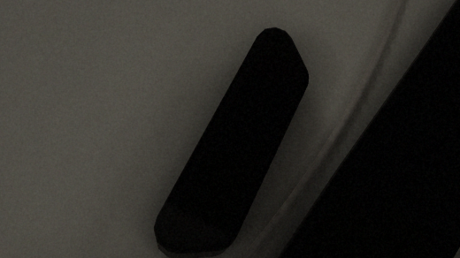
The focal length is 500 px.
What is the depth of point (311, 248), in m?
0.13
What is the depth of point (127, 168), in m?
0.14
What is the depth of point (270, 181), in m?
0.15
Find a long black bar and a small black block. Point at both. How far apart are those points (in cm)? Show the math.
Long black bar: at (349, 241), depth: about 13.2 cm
Small black block: at (247, 141), depth: about 12.9 cm
Offset across the image: about 3.8 cm
Depth offset = 13.2 - 12.9 = 0.3 cm
Straight-line distance = sqrt(offset across the image^2 + depth offset^2) = sqrt(3.8^2 + 0.3^2) = 3.8 cm
